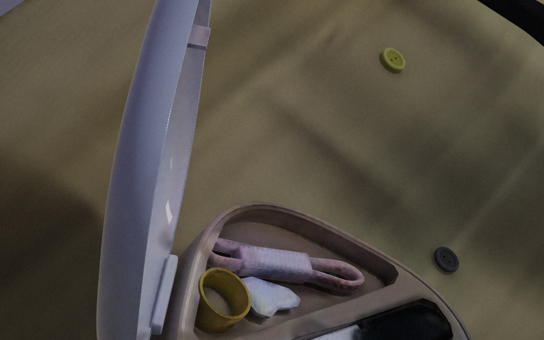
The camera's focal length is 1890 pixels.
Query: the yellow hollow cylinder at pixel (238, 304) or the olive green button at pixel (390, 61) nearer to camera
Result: yellow hollow cylinder
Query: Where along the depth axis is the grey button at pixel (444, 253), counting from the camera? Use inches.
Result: 29.0
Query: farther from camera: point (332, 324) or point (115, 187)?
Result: point (332, 324)
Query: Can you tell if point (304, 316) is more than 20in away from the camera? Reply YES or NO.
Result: YES.
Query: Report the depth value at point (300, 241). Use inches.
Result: 25.7
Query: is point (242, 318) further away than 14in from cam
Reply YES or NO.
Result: YES.
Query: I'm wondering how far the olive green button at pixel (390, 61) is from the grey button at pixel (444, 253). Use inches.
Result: 3.7
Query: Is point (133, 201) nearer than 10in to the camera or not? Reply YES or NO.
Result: NO.
